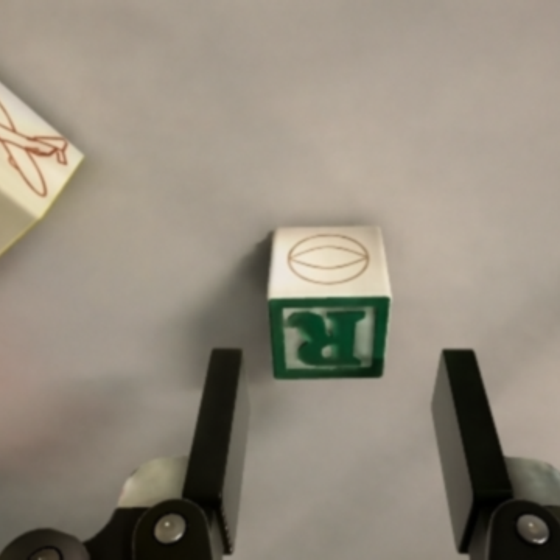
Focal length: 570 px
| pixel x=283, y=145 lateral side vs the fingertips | left |
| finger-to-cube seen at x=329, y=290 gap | 1.9 centimeters |
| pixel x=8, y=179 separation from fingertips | 8.4 centimeters |
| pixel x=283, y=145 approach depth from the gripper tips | 4.1 centimeters |
